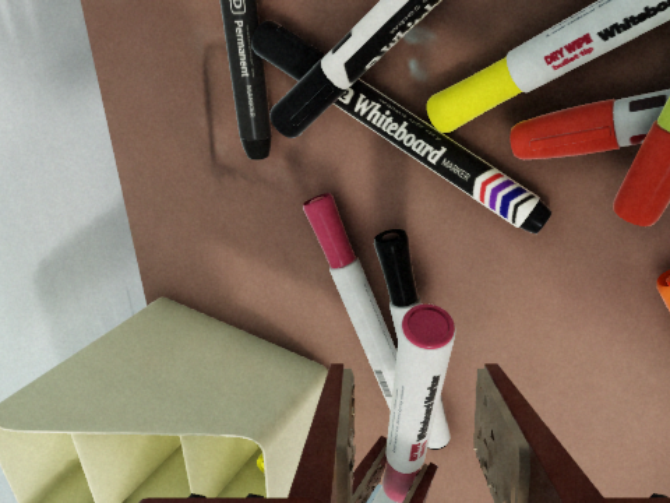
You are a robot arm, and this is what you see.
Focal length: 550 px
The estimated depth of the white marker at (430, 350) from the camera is 0.155 m.
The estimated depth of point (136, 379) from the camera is 0.335 m.
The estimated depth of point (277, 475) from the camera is 0.320 m.
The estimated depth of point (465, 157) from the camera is 0.223 m.
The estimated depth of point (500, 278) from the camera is 0.253 m.
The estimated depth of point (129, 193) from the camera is 0.374 m.
